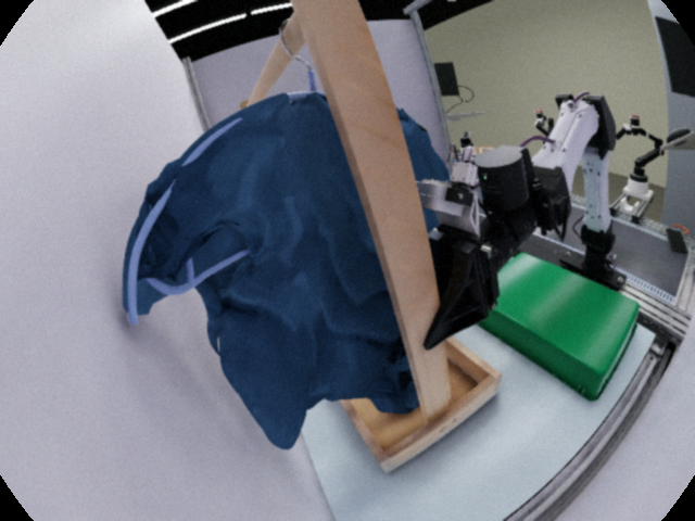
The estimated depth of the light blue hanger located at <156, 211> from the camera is 136 mm.
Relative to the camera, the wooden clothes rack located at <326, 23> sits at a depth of 146 mm.
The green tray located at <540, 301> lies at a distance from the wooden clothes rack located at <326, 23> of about 580 mm.
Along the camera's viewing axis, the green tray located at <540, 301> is 477 mm out.
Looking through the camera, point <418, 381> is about 313 mm away.
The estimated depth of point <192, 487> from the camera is 108 mm.
